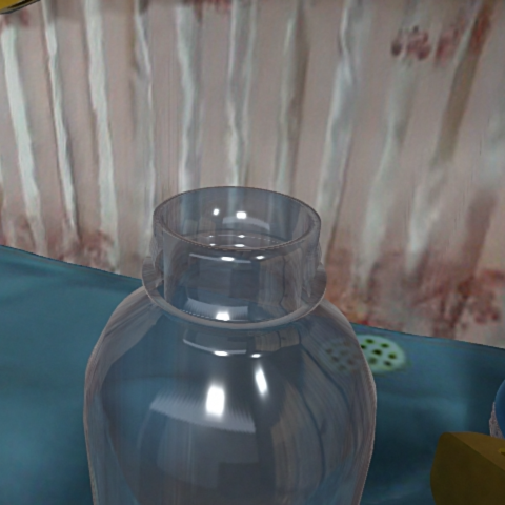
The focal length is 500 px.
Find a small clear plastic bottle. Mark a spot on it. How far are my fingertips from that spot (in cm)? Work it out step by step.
Where the fingertips would meet: pixel (184, 457), depth ≈ 9.1 cm
Small clear plastic bottle: pixel (273, 382), depth ≈ 6.9 cm
Forward = object depth - fingertip depth = 6.9 - 9.1 = -2.2 cm
Right of the fingertips ≈ 1.2 cm
Down from the fingertips ≈ -1.9 cm
Total distance = √(forward² + right² + down²) = √((-2.2)² + 1.2² + (-1.9)²) = 3.1 cm
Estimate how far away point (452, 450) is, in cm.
8.5
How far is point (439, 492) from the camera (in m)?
0.090
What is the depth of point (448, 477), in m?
0.086
